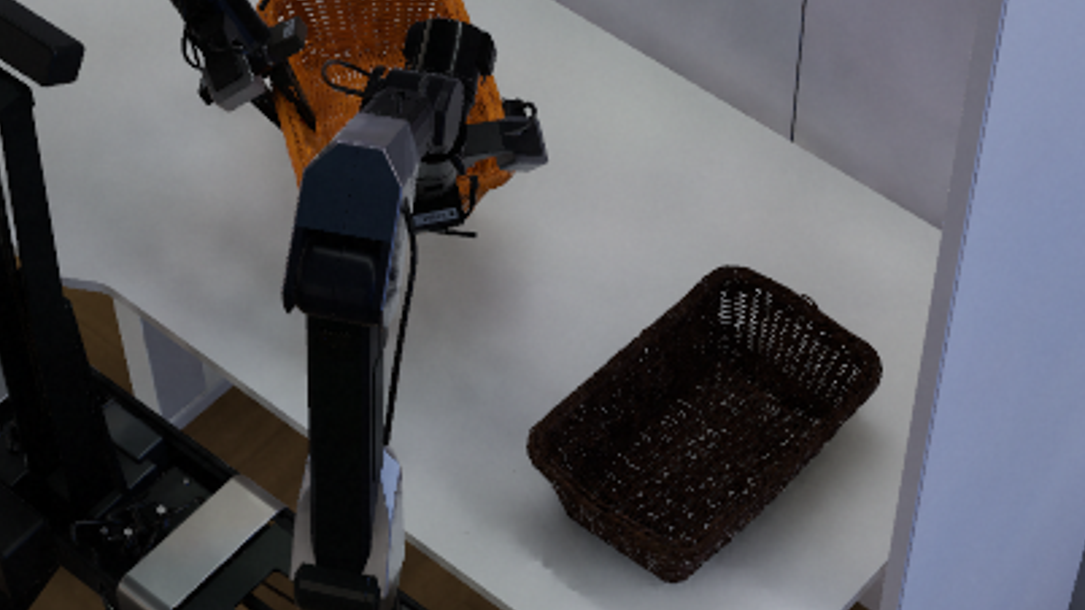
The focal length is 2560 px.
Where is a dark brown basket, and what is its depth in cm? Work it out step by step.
Position in the image: (622, 384)
Edges: (583, 527), (822, 310)
Span in pixels = √((822 - 583)² + (527 - 310)²) = 323 px
Physical span ≈ 29.3 cm
Depth = focal length × physical span / span in pixels = 2560 × 29.3 / 323 = 232.2 cm
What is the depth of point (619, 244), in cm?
250.0
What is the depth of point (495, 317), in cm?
244.2
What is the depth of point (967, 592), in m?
2.342
